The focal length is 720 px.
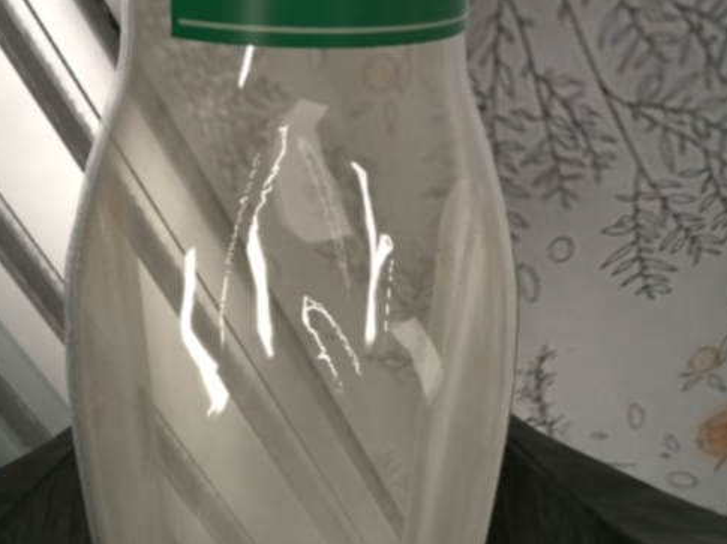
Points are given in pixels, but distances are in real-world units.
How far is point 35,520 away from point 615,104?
0.142 meters

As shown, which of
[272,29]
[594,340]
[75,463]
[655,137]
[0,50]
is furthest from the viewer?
[594,340]

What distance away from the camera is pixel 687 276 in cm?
18.7

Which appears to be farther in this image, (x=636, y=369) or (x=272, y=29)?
(x=636, y=369)

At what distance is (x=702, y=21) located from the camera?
0.519 feet

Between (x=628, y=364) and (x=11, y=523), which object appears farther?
(x=628, y=364)

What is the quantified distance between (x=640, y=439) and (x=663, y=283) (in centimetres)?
5.1

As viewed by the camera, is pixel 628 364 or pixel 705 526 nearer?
pixel 705 526

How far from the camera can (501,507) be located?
4.16 inches

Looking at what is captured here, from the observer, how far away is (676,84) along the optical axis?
0.164m

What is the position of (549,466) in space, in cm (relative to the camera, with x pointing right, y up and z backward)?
(2.3, -2.5, -9.1)

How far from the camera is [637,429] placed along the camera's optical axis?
0.683 feet

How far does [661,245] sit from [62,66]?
14.8cm

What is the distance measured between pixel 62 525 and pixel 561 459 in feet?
0.215

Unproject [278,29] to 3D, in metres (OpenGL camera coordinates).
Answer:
(-0.008, 0.023, -0.069)

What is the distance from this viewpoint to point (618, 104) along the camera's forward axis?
16.4cm

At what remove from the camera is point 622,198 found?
175 mm

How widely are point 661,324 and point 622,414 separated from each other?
0.030m

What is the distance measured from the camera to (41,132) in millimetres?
155

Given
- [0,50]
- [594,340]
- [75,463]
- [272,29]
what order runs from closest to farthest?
[272,29] < [75,463] < [0,50] < [594,340]

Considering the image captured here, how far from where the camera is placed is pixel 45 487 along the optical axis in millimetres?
85

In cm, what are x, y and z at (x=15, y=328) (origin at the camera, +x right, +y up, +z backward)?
(-8.7, -1.4, -17.6)
